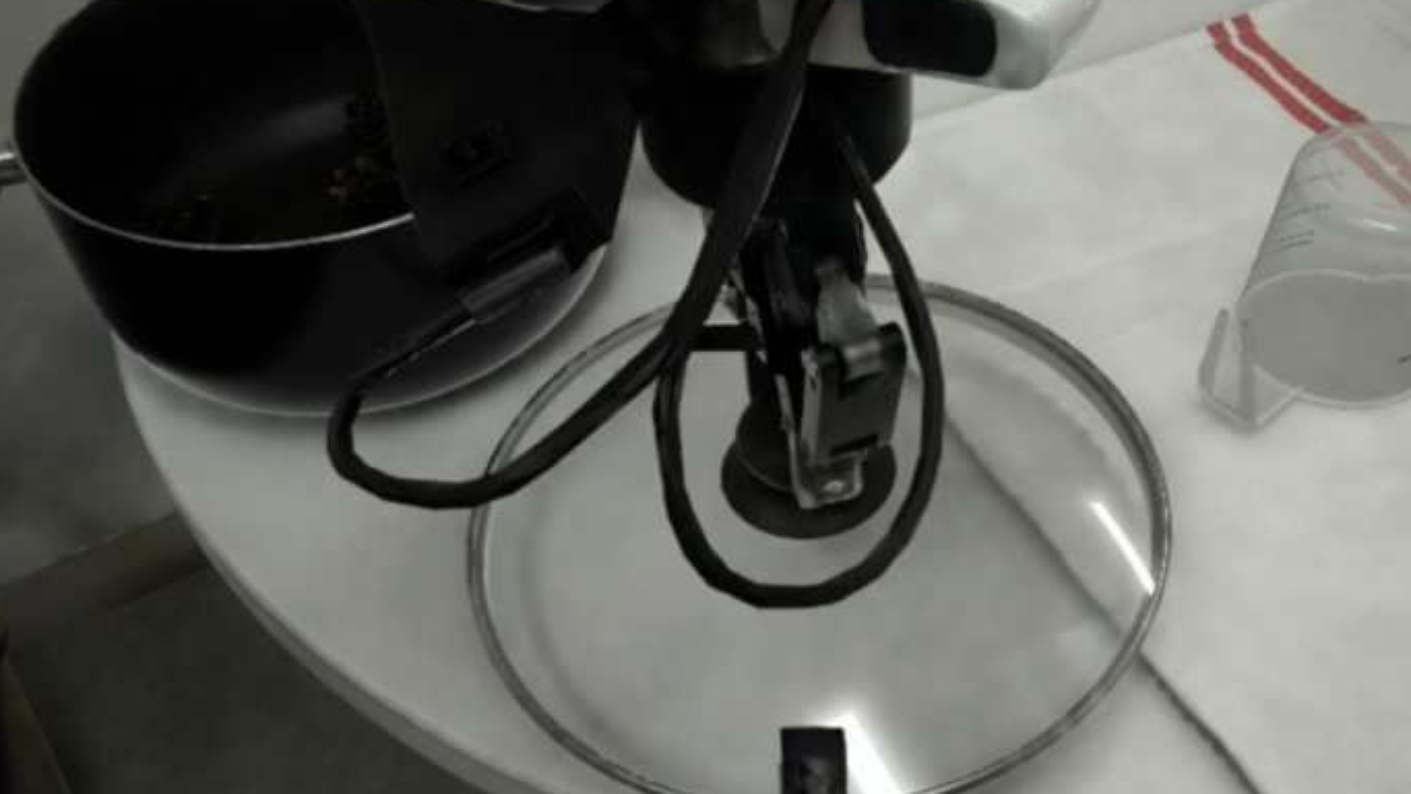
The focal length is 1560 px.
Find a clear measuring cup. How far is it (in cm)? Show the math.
Position in the image: (1358, 298)
Edge pixels: (1308, 399), (1404, 124)
Size in pixels = √((1404 - 1308)² + (399 - 124)²) = 291 px
True size ≈ 10.9 cm
Distance = focal length · true size / size in pixels = 1560 · 10.9 / 291 = 58.4 cm
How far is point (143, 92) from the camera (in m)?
0.723
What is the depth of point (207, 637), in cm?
152.8
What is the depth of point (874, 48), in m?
0.351
